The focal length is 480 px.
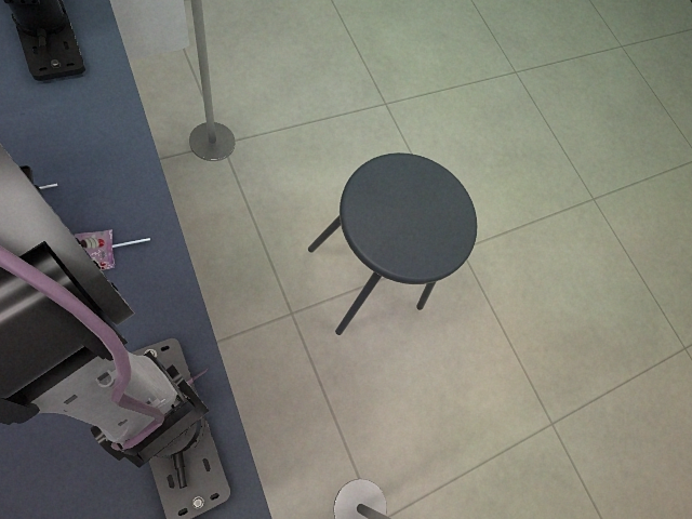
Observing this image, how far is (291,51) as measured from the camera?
175.1cm

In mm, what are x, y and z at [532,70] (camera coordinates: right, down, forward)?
(760, -768, 1951)

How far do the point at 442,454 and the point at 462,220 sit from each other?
688 millimetres

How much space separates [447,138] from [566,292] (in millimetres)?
678

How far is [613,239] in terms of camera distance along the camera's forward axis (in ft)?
5.67

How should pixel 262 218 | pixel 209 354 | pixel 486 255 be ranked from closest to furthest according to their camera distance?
pixel 209 354, pixel 262 218, pixel 486 255

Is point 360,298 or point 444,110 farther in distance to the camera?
point 444,110

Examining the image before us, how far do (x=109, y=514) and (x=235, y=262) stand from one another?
93.8 cm

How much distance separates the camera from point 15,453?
54.5 cm

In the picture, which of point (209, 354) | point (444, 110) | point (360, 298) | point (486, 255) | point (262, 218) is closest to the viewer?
point (209, 354)

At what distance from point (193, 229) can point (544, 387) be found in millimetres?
1169

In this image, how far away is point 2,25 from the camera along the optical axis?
28.70 inches

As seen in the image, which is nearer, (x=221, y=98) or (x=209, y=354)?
(x=209, y=354)

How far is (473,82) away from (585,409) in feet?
4.06

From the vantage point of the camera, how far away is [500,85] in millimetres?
1887

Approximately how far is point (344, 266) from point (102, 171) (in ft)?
2.93

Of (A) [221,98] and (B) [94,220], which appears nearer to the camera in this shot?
(B) [94,220]

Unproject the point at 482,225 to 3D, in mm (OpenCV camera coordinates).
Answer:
(468, -117, 1644)

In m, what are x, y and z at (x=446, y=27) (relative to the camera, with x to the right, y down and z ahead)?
(0.404, -0.935, 1.942)

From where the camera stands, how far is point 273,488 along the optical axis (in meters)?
1.25

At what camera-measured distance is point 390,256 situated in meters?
1.03

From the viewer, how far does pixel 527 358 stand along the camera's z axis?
4.927ft

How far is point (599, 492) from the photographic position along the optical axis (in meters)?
1.40
